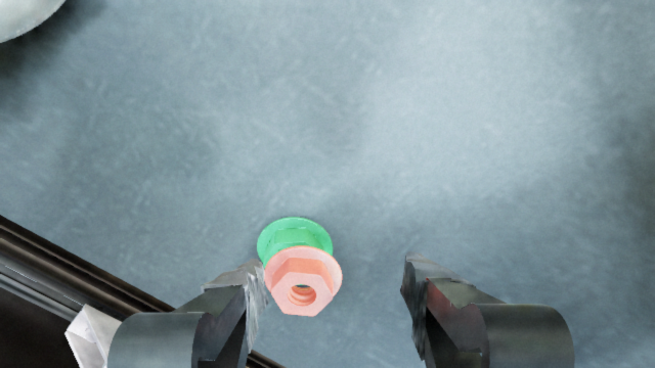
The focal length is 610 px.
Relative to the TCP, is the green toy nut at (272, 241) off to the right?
no

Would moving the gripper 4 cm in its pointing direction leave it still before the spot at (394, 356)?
yes

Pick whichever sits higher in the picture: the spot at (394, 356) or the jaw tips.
the jaw tips

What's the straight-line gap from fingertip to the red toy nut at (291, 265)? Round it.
5 cm

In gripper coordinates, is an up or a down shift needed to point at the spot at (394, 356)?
down

